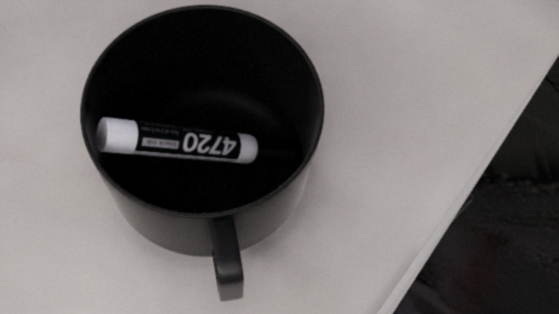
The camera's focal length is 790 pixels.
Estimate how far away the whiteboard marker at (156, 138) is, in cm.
45.8
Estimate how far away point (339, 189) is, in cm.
48.3
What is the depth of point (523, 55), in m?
0.524
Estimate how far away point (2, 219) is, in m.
0.478
